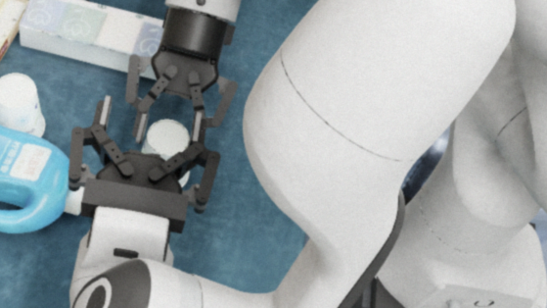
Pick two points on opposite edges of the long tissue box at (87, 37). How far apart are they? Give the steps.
Real size ≈ 8.1 cm
Edges: (82, 60), (96, 4)
Apparent size = √((96 − 82)² + (60 − 4)²) = 58 px
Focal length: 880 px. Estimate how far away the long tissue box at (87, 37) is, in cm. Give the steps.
Depth = focal length × real size ÷ apparent size = 880 × 8.1 ÷ 58 = 122.9 cm
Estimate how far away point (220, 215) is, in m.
1.134
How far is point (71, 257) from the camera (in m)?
1.083
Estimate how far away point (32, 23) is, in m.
1.208
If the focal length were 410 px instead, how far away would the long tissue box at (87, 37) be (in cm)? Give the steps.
Depth = focal length × real size ÷ apparent size = 410 × 8.1 ÷ 58 = 57.3 cm
